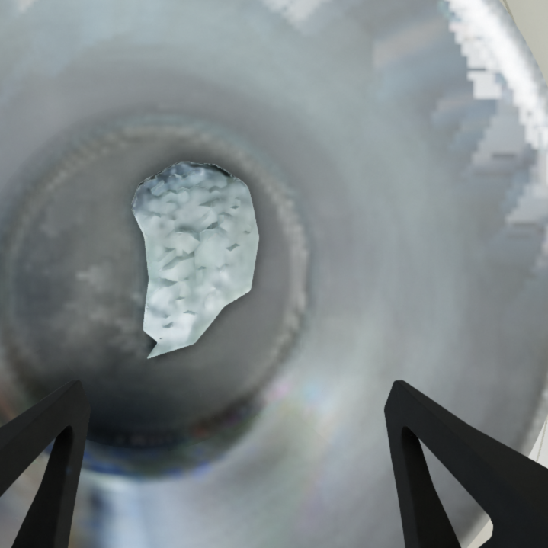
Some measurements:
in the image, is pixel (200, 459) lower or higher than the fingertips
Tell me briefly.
In the image, pixel (200, 459) appears lower than the fingertips.
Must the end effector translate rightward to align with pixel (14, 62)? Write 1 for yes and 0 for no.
0
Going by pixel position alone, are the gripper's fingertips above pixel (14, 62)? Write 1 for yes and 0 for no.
0.
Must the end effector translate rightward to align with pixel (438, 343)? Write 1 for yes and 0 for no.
1
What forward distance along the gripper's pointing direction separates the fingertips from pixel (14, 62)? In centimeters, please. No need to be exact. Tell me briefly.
Something like 6 cm.
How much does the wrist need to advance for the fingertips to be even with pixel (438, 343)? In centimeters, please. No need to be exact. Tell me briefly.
Approx. 8 cm.
